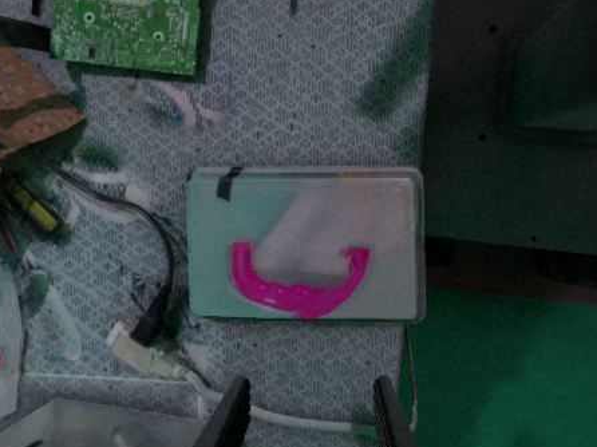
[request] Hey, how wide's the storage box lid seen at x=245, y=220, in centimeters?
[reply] 10.8 centimeters
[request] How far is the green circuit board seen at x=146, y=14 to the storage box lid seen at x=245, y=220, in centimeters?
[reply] 16.9 centimeters
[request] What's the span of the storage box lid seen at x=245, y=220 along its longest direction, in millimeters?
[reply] 167 millimeters
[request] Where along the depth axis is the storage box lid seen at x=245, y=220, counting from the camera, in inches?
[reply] 10.9 inches
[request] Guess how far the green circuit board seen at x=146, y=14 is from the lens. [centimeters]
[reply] 29.2 centimeters
